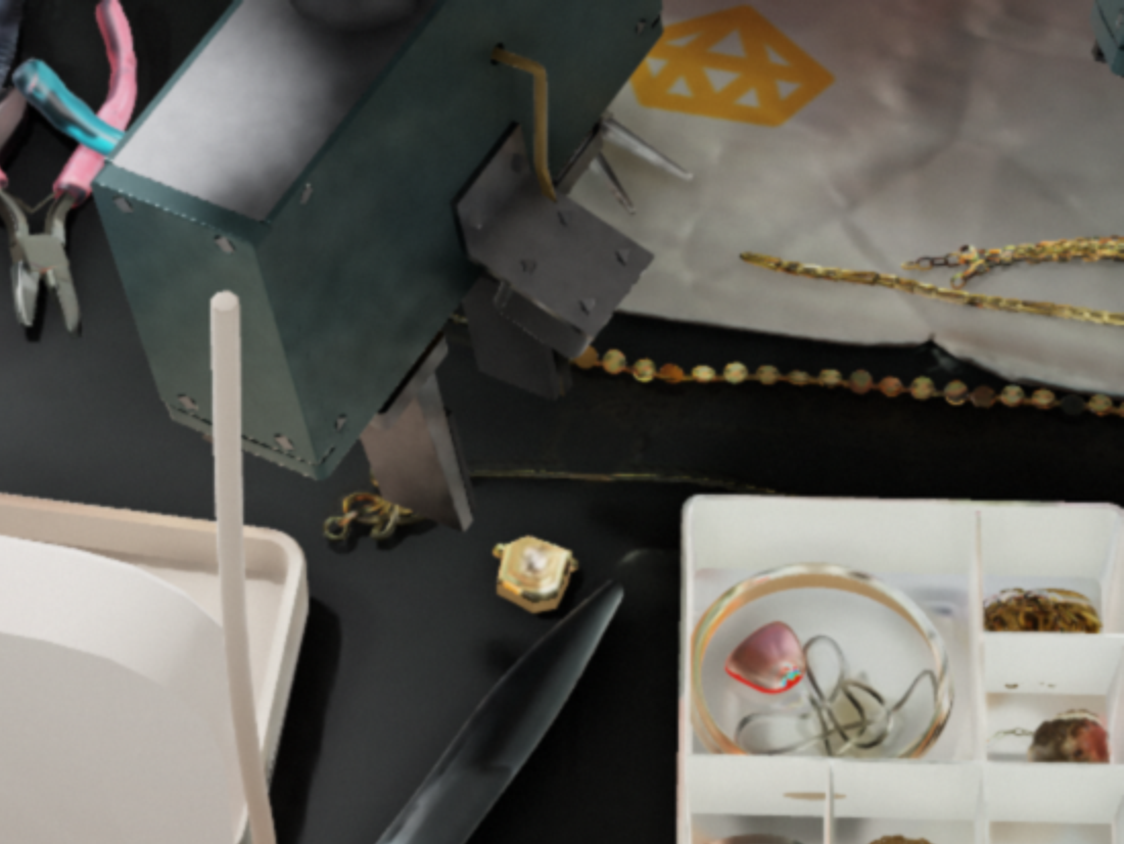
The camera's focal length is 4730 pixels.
How about the octagonal gold pendant near 528,587, does it exceed 5 cm across?
no
What distance is there between the pink pendant near 781,659 and the gold bangle near 714,742? Give it in cm. Number only.
3.3
